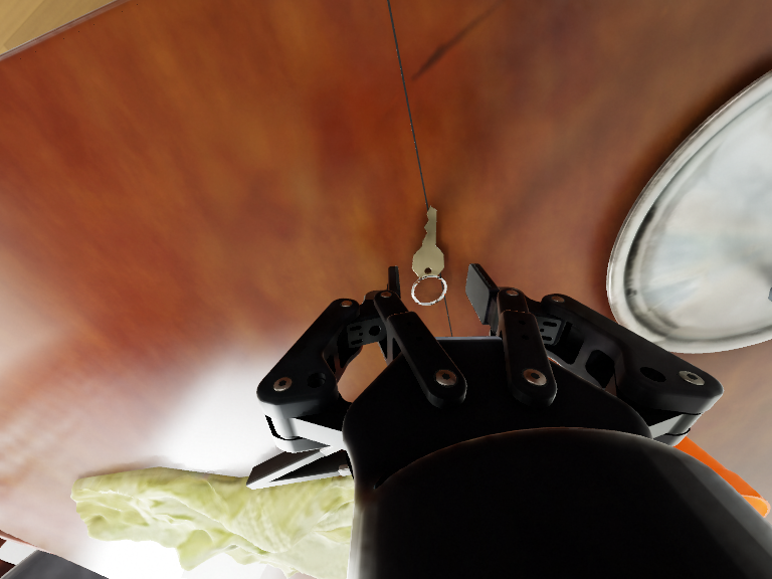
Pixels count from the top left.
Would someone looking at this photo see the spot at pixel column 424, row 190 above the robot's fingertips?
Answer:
yes
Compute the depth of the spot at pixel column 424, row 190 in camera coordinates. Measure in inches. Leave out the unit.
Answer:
6
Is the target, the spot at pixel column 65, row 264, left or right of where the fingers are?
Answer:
left
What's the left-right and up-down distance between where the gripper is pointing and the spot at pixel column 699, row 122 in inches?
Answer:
right: 5, up: 3
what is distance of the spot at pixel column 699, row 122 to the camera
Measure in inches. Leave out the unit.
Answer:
5
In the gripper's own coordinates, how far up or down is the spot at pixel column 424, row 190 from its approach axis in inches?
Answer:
up: 2
